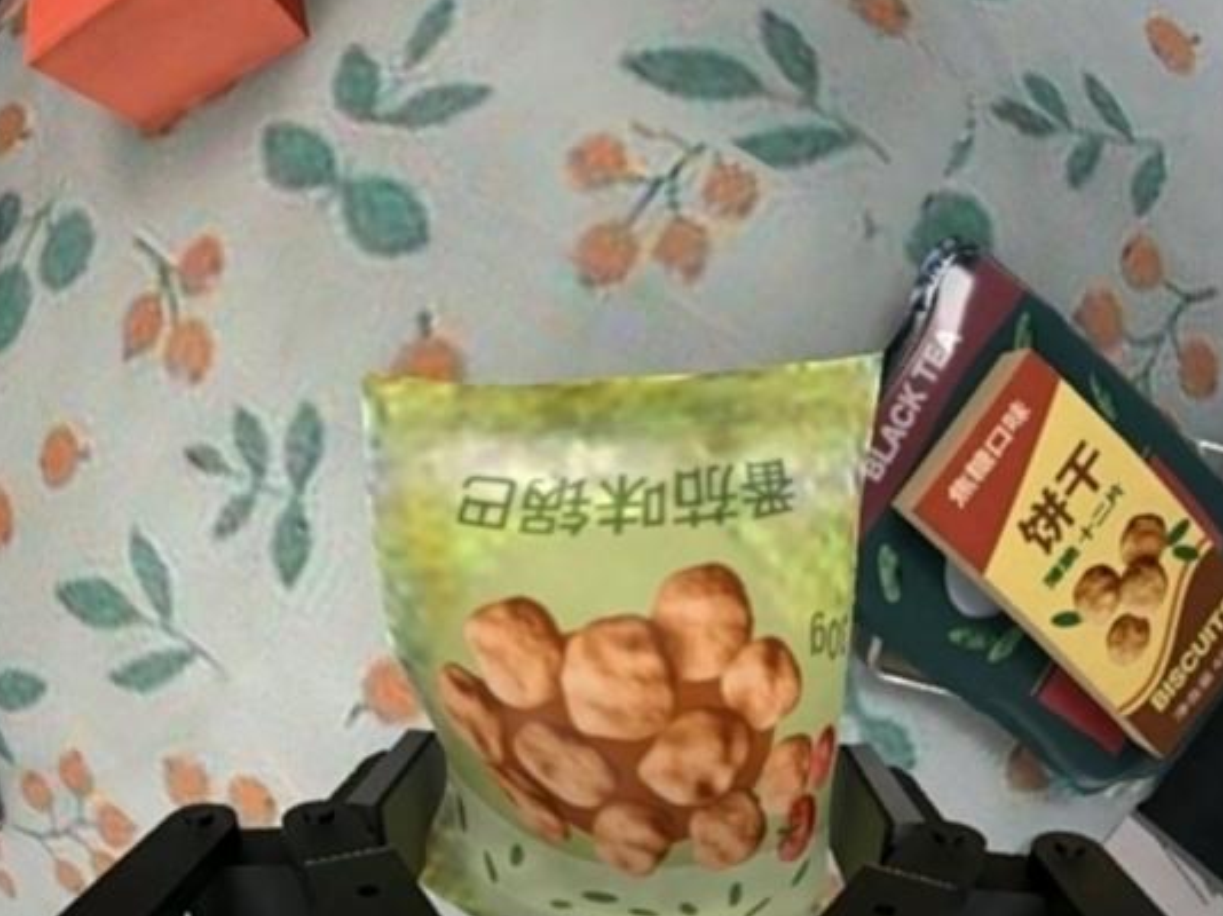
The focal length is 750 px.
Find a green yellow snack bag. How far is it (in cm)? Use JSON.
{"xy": [578, 729], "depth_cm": 11.4}
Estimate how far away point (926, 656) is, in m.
0.197
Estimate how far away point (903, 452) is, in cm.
18.5
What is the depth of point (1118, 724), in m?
0.199
